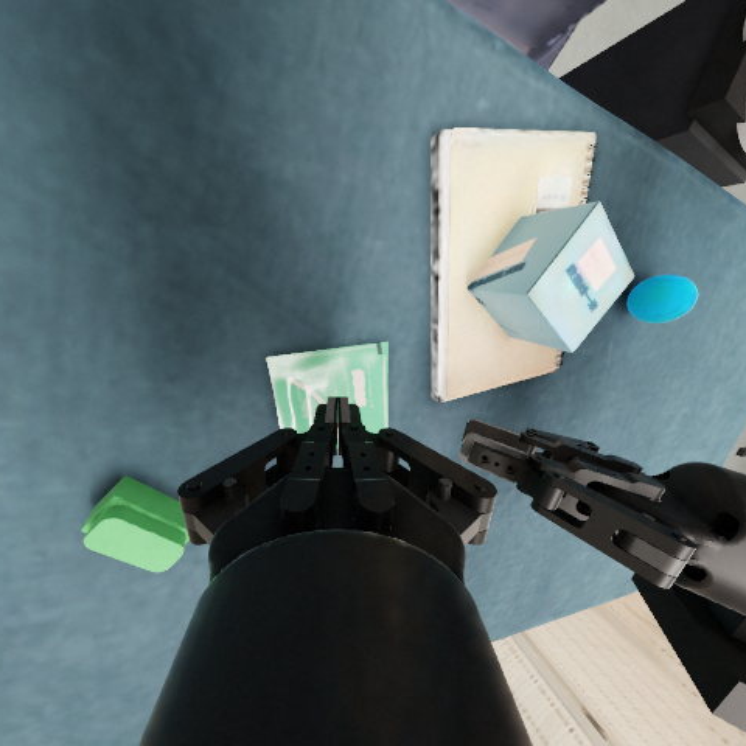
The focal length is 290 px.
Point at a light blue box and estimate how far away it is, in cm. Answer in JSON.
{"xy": [546, 261], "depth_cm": 18.9}
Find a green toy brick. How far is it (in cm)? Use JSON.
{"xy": [131, 519], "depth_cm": 19.0}
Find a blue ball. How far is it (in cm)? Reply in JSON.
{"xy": [661, 306], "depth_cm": 29.4}
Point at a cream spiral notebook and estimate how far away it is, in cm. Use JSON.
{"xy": [476, 347], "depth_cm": 26.6}
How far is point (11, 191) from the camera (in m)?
0.149
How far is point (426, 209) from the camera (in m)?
0.223
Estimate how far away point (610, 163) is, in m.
0.266
